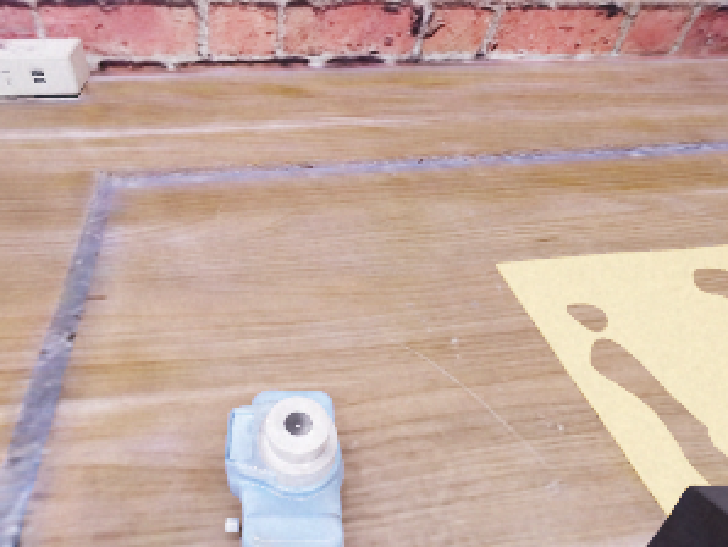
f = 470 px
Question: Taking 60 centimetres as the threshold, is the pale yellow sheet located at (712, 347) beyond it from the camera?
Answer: no

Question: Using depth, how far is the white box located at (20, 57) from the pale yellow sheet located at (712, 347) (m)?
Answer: 0.684 metres

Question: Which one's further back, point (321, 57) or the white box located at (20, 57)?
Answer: point (321, 57)

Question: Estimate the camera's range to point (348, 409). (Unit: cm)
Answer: 26.4 centimetres

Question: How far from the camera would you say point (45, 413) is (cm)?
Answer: 22.9 centimetres

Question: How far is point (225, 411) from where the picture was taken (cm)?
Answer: 25.0 centimetres

